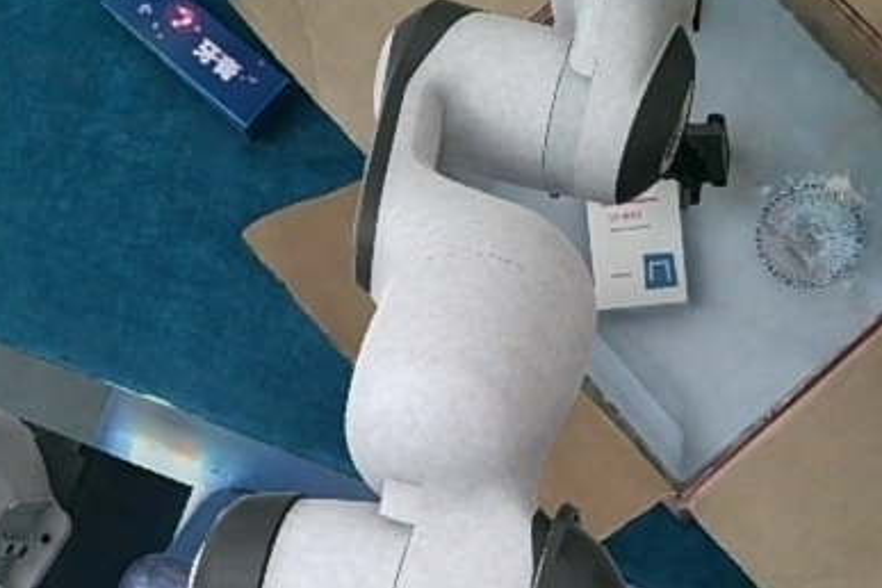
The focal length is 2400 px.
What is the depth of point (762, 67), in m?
1.818
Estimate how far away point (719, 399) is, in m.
1.791
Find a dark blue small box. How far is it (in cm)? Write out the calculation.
Position in the image: (172, 35)
Edges: (177, 73), (220, 23)
Size in the image = √((220 - 177)² + (73 - 23)²) = 66 px
Real size ≈ 5.2 cm
Depth = focal length · real size / size in the image = 2400 · 5.2 / 66 = 189.1 cm
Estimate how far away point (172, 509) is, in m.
2.207
